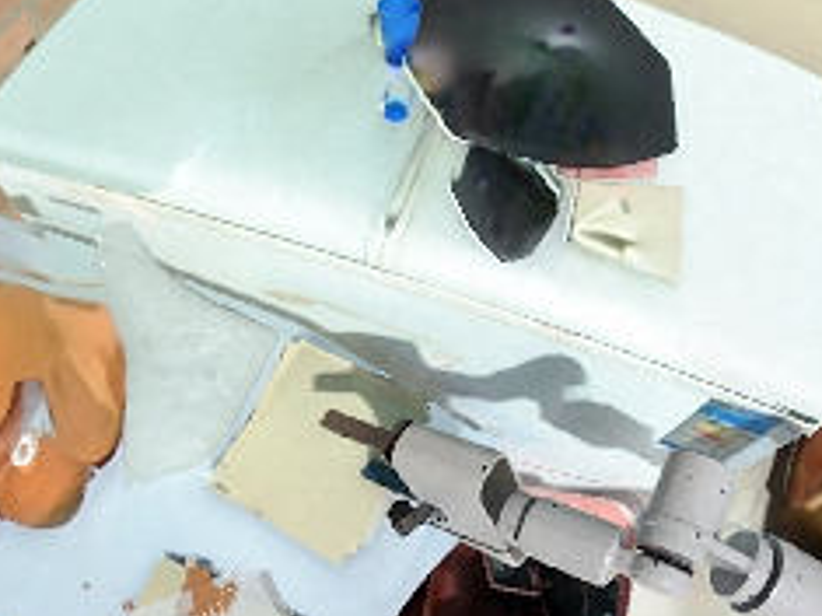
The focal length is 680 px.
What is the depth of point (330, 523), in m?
0.695
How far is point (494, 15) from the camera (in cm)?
77.0
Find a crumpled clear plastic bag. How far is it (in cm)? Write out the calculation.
Location: (211, 355)
Opposite edges: (125, 353), (279, 333)
Span in pixels = √((279 - 125)² + (353 - 333)²) = 155 px
Physical span ≈ 18.1 cm
Depth = focal length · physical span / span in pixels = 680 · 18.1 / 155 = 79.4 cm
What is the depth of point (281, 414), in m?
0.744
